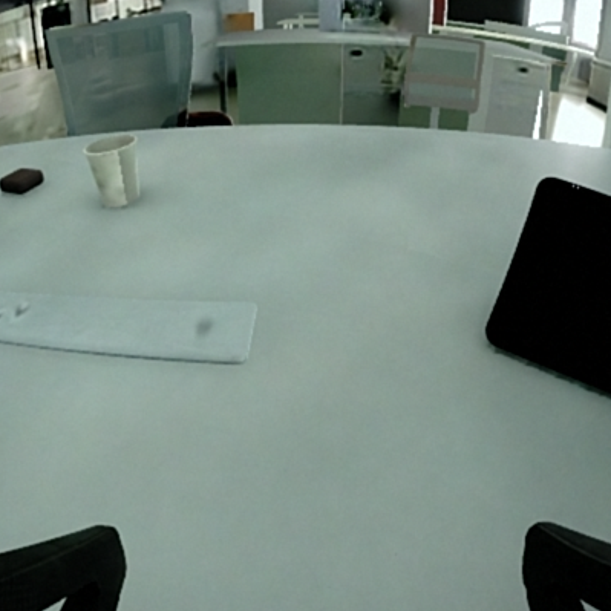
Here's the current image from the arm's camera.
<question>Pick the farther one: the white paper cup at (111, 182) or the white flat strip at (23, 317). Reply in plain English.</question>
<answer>The white paper cup, I'd say.</answer>
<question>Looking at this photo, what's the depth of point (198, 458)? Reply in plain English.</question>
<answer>Point (198, 458) sits about 257 millimetres away.</answer>
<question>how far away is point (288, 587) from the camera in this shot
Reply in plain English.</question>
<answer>Approximately 194 millimetres.</answer>
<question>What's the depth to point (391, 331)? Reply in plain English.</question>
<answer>Somewhere near 343 millimetres.</answer>
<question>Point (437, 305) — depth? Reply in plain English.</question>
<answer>Point (437, 305) sits about 366 millimetres away.</answer>
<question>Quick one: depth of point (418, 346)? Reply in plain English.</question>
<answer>That's 329 millimetres.</answer>
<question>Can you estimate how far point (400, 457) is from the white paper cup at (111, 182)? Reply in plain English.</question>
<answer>Roughly 467 millimetres.</answer>
